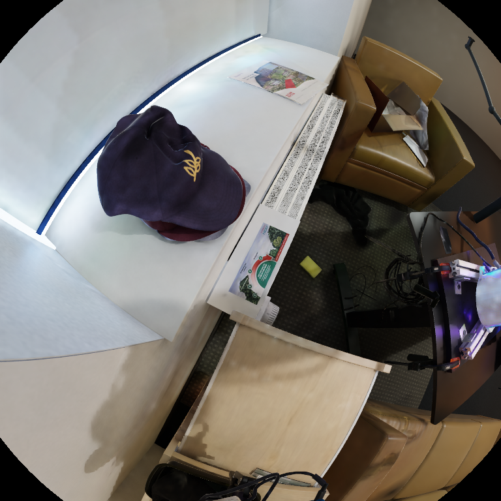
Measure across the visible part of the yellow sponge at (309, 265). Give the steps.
True span ≈ 11.2 cm
Edges: (303, 259), (317, 273)
Span in the image = √((317 - 303)² + (273 - 259)²) = 20 px
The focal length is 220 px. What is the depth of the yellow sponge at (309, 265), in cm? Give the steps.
Depth = focal length · true span / span in the image = 220 · 11.2 / 20 = 123.2 cm
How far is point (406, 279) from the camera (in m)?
0.458
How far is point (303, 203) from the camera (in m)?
0.596
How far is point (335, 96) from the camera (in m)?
0.800
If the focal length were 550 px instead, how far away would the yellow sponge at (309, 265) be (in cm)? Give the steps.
Depth = focal length · true span / span in the image = 550 · 11.2 / 20 = 308.0 cm
